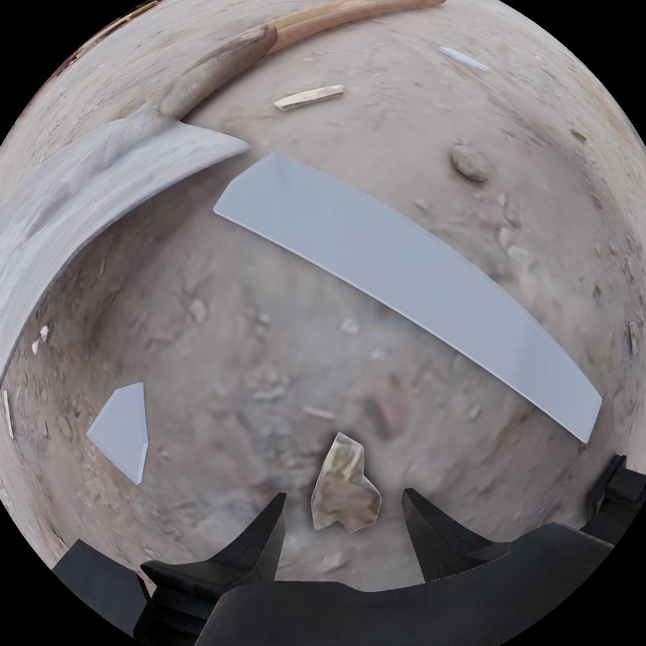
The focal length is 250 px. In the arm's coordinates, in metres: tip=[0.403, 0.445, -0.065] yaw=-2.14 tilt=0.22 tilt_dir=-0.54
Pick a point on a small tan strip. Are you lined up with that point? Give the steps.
Small tan strip: pixel (286, 102)
Spot straight below the gripper: (345, 495)
Error right in the picture ≈ -0.037 m
Error up in the picture ≈ 0.251 m
Picture right, in the arm's axes = (cos(yaw), sin(yaw)) = (cos(-2.14), sin(-2.14)) = (-0.539, -0.842)
Picture up, in the arm's axes = (-sin(yaw), cos(yaw)) = (0.842, -0.539)
Move = error right × picture right + error up × picture up = -0.037 × (-0.539, -0.842) + 0.251 × (0.842, -0.539) = (0.231, -0.104) m
New position = tip + move = (0.403, 0.445) + (0.231, -0.104) = (0.634, 0.341) m
Distance to move = √(0.231² + (-0.104)²) = 0.253 m
Lined up (within 0.02 m)? 0.253 ≥ 0.02, so no
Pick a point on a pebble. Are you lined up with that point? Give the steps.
Pebble: pixel (474, 163)
Spot straight below the gripper: (345, 495)
Error right in the picture ≈ 0.086 m
Error up in the picture ≈ 0.192 m
Picture right, in the arm's axes = (cos(yaw), sin(yaw)) = (cos(-2.14), sin(-2.14)) = (-0.539, -0.842)
Picture up, in the arm's axes = (-sin(yaw), cos(yaw)) = (0.842, -0.539)
Move = error right × picture right + error up × picture up = 0.086 × (-0.539, -0.842) + 0.192 × (0.842, -0.539) = (0.115, -0.176) m
New position = tip + move = (0.403, 0.445) + (0.115, -0.176) = (0.518, 0.269) m
Distance to move = √(0.115² + (-0.176)²) = 0.210 m
Lined up (within 0.02 m)? 0.210 ≥ 0.02, so no
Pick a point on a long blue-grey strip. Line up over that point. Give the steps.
Long blue-grey strip: pixel (288, 218)
Spot straight below the gripper: (345, 495)
Error right in the picture ≈ -0.029 m
Error up in the picture ≈ 0.144 m
Picture right, in the arm's axes = (cos(yaw), sin(yaw)) = (cos(-2.14), sin(-2.14)) = (-0.539, -0.842)
Picture up, in the arm's axes = (-sin(yaw), cos(yaw)) = (0.842, -0.539)
Move = error right × picture right + error up × picture up = -0.029 × (-0.539, -0.842) + 0.144 × (0.842, -0.539) = (0.137, -0.053) m
New position = tip + move = (0.403, 0.445) + (0.137, -0.053) = (0.540, 0.392) m
Distance to move = √(0.137² + (-0.053)²) = 0.147 m
Lined up already (within 0.02 m)? 0.147 ≥ 0.02, so no
